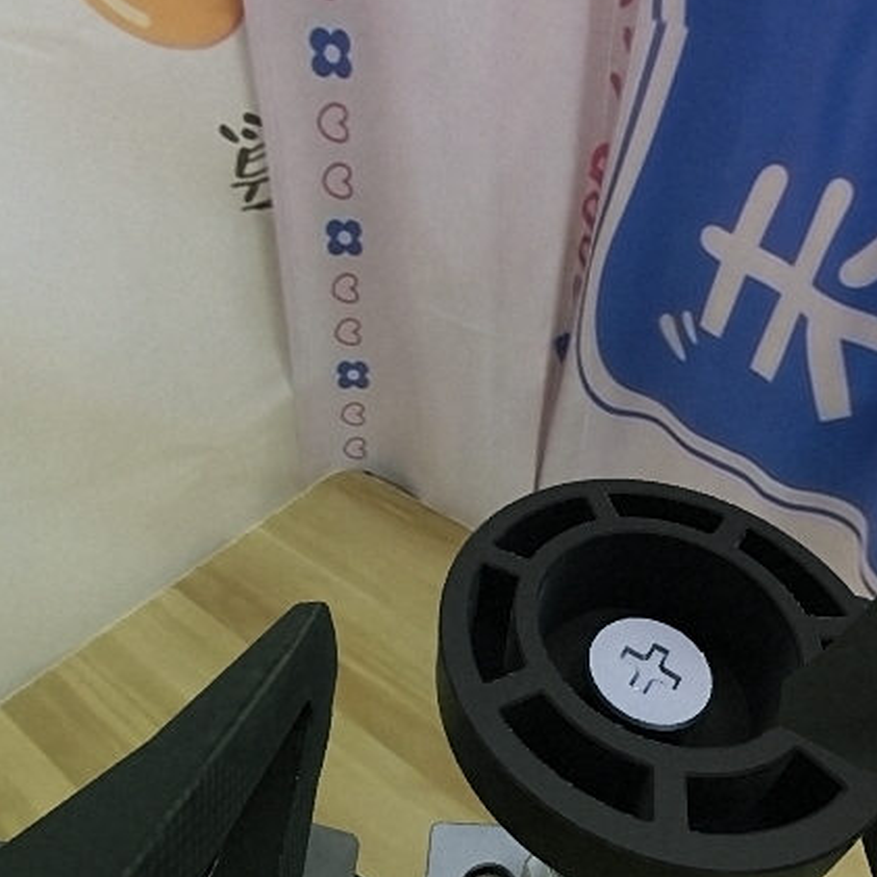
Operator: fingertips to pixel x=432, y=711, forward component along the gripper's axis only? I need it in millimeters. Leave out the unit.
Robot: 229
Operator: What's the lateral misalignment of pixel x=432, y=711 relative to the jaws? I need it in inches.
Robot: 2.8 left
